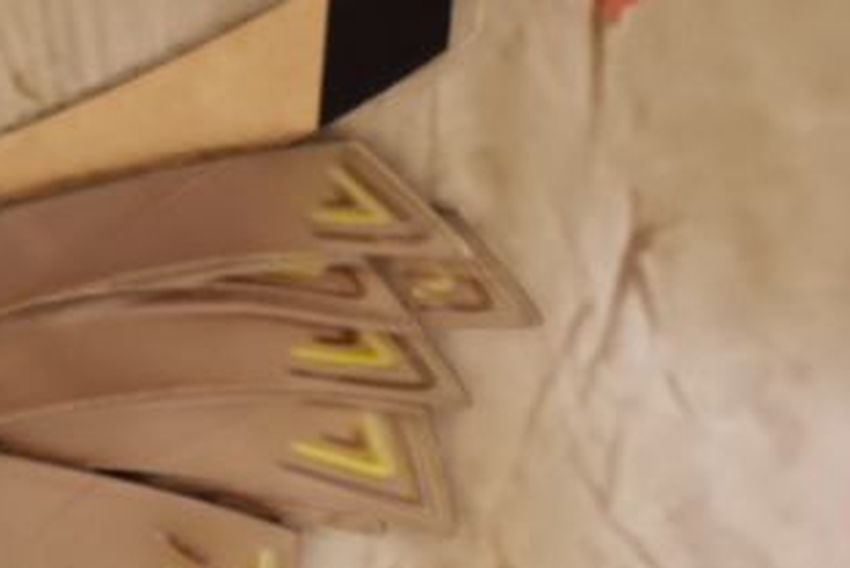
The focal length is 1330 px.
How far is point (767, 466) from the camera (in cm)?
40.6
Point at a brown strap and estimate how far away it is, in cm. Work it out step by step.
Position in the image: (267, 498)
Edges: (98, 470), (384, 527)
Size in the image = sqrt((384 - 98)**2 + (527 - 470)**2) = 292 px
Actual size ~ 8.6 cm
Depth = focal length * actual size / size in the image = 1330 * 8.6 / 292 = 39.2 cm
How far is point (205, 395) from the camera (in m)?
0.389
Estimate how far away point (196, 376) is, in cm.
38.5
